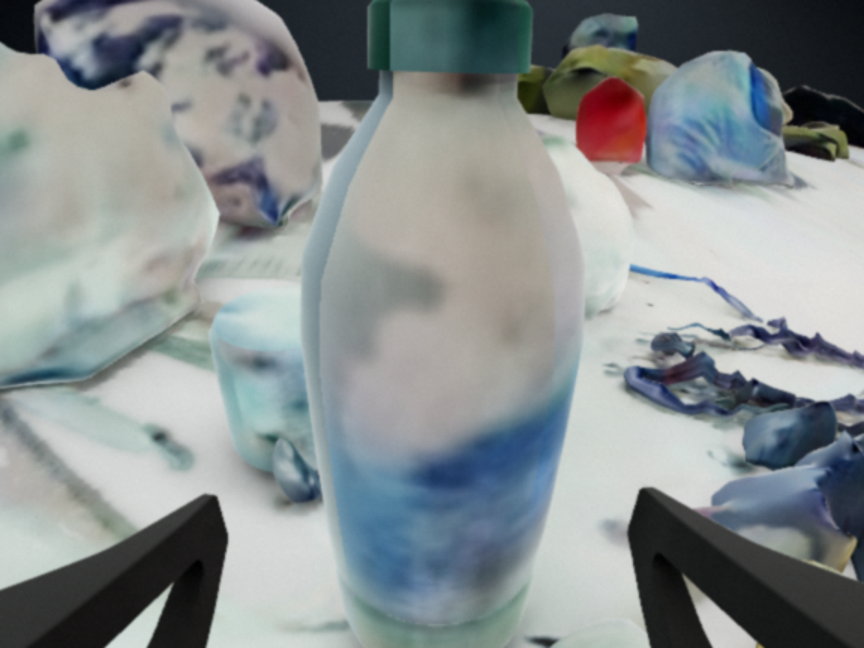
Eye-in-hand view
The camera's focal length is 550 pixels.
> wrist view, how much up or down to line the jaws with the water bottle at (414,288)?
up: 0.050 m
> Quick check: pixel (105,215) or pixel (491,290), which is closer to the claw?
pixel (491,290)
> remaining TCP advance to the water bottle at (414,288)?
approx. 0.008 m
> What lateral correction lines the TCP up with pixel (764,437)?
right: 0.182 m
> How far away along the pointing direction is pixel (764,437) from the gripper fingertips?
approx. 0.125 m
> Which way is the water bottle at (414,288) from the fingertips, left or right, and how far?
left: 0.002 m
